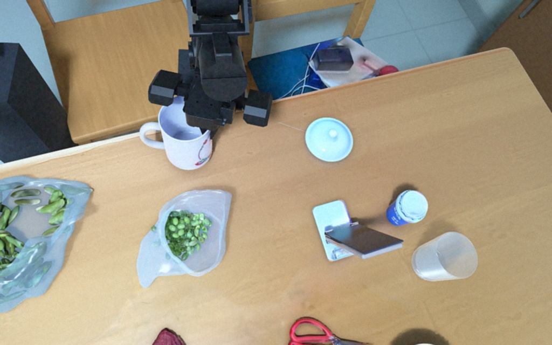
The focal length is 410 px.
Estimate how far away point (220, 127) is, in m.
0.826
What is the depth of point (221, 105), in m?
0.573
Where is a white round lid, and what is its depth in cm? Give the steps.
Location: (322, 138)
Opposite edges: (312, 122), (345, 156)
Size in the image = √((345 - 312)² + (156 - 122)²) = 47 px
Physical size ≈ 10.0 cm
Depth = focal length × physical size / size in the image = 410 × 10.0 / 47 = 87.2 cm
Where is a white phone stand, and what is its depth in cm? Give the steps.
Location: (337, 209)
Opposite edges: (319, 235), (358, 222)
Size in the image = √((358 - 319)² + (235 - 222)²) = 41 px
Physical size ≈ 7.6 cm
Depth = focal length × physical size / size in the image = 410 × 7.6 / 41 = 76.0 cm
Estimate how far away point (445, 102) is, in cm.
92.7
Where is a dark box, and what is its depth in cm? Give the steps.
Location: (339, 63)
Opposite edges: (313, 61), (352, 60)
Size in the image = √((352 - 313)² + (61 - 60)²) = 39 px
Physical size ≈ 11.8 cm
Depth = focal length × physical size / size in the image = 410 × 11.8 / 39 = 124.1 cm
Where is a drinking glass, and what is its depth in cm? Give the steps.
Location: (444, 257)
Opposite edges: (411, 259), (476, 253)
Size in the image = √((476 - 411)² + (259 - 253)²) = 65 px
Physical size ≈ 11.7 cm
Depth = focal length × physical size / size in the image = 410 × 11.7 / 65 = 73.8 cm
